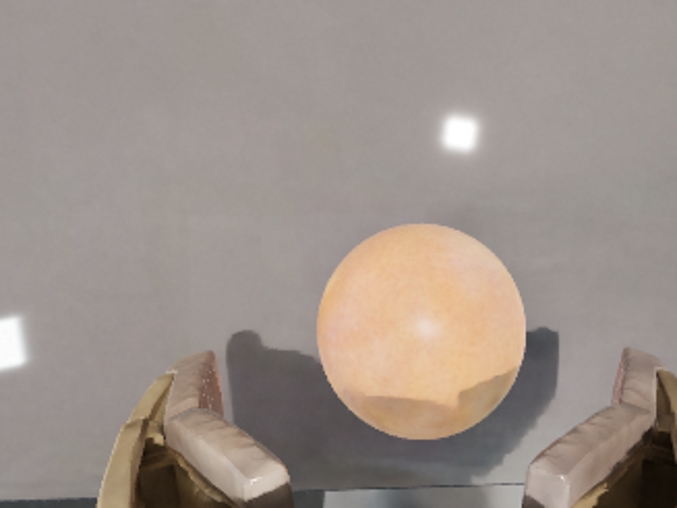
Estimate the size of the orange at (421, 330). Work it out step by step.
Physical span ≈ 7.8 cm
Opposite edges: (421, 223), (421, 439)
Span in the image = 439 - 223 = 216 px
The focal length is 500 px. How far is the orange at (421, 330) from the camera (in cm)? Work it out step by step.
Depth = focal length * physical span / span in the image = 500 * 7.8 / 216 = 18.1 cm
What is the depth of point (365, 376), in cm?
17.5
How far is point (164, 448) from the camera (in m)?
0.121
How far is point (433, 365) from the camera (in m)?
0.170
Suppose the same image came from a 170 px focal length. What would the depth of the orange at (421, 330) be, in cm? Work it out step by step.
Depth = focal length * physical span / span in the image = 170 * 7.8 / 216 = 6.1 cm
